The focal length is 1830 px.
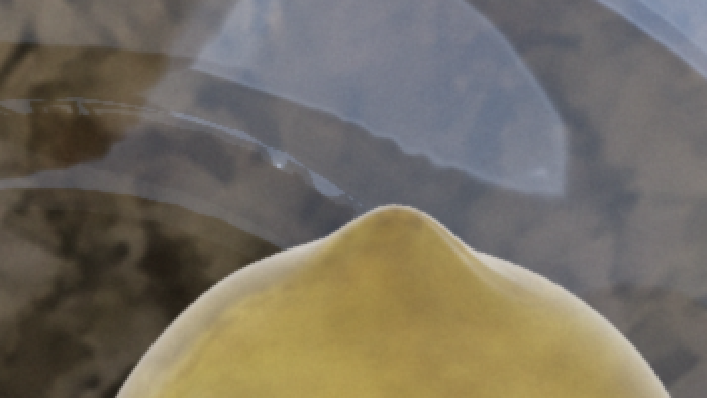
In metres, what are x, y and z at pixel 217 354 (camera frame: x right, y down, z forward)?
(-0.011, 0.013, 0.148)

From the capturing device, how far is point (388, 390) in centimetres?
14.1

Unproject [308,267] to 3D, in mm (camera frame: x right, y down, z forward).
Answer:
(-4, 6, 151)

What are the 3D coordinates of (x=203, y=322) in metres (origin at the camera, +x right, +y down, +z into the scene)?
(-0.013, 0.010, 0.152)

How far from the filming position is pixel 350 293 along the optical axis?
0.483 ft

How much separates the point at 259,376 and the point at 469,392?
0.017 metres

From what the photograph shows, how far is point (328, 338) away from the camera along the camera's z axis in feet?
0.475

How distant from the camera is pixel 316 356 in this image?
14.4cm

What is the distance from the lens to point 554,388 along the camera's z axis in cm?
14.5

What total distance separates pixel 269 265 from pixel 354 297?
0.012 m

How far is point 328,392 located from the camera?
0.142 meters

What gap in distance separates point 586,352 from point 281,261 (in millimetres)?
27

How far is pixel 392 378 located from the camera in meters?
0.142

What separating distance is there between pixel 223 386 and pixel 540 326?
1.03 inches

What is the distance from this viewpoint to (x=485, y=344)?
145 millimetres

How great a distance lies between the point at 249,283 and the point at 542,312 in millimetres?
25

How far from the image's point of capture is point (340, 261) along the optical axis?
0.490 ft
